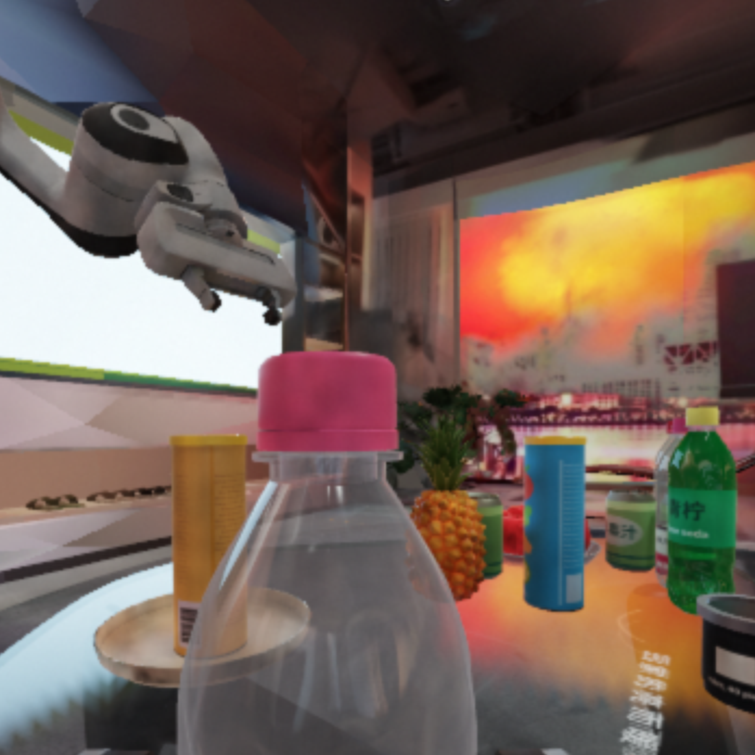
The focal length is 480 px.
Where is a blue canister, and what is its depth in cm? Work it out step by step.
Pixel: (565, 582)
Edges: (555, 436), (555, 611)
Apparent size = 611 - 436 = 175 px
Physical size: about 20.0 cm
Depth = focal length * physical size / apparent size = 480 * 20.0 / 175 = 54.9 cm
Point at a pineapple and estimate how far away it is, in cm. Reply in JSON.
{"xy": [450, 528], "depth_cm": 55.6}
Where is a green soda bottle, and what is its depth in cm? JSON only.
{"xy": [704, 456], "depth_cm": 52.7}
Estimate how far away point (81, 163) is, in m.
0.54
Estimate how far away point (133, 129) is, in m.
0.53
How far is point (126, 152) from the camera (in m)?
0.53
